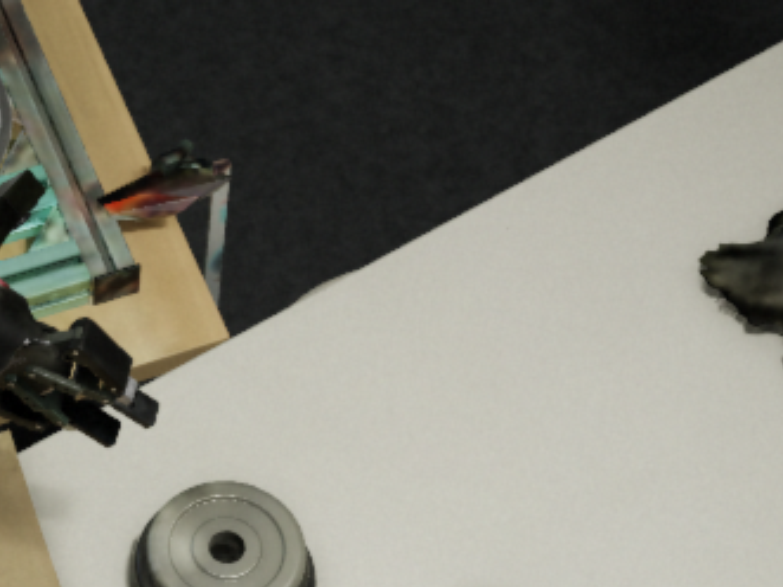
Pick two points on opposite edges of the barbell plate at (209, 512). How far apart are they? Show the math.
True size ≈ 11.8 cm
Edges: (146, 552), (305, 552)
Apparent size = 305 - 146 = 159 px
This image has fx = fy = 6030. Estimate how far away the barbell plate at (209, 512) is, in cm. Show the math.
Distance from the camera = focal length · true size / apparent size = 6030 · 11.8 / 159 = 447.5 cm
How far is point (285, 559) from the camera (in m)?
4.50
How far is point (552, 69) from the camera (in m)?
5.82
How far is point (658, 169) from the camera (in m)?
4.73
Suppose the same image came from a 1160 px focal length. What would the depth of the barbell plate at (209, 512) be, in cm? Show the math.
Distance from the camera = focal length · true size / apparent size = 1160 · 11.8 / 159 = 86.1 cm
